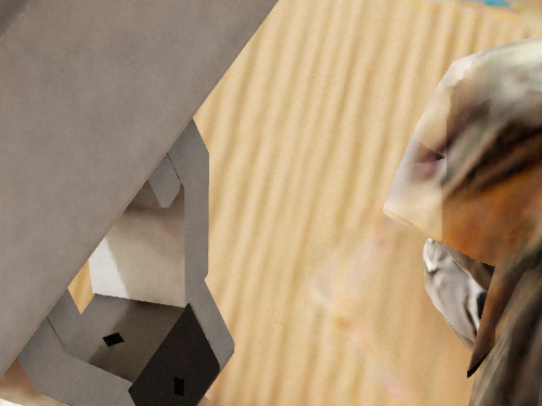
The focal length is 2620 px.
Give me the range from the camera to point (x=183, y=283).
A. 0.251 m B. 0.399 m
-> B
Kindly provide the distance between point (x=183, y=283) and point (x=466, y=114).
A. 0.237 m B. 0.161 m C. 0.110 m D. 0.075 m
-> D
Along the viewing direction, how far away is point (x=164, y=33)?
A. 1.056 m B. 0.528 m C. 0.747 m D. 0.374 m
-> D
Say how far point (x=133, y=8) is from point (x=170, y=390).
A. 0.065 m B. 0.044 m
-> A
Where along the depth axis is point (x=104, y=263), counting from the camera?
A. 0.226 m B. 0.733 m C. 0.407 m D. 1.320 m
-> C
